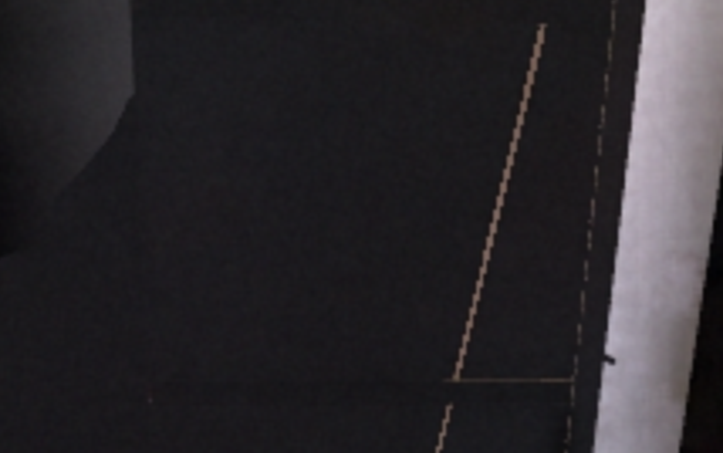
How much distance separates the camera from pixel x=1, y=82? Tell me briefly. Somewhere near 80.2 cm.
How much distance separates the camera from pixel x=52, y=400? Tell me briefly. Somewhere near 79.1 cm.
How much distance separates the camera from pixel x=552, y=403? Tell me briefly. Somewhere near 80.3 cm.
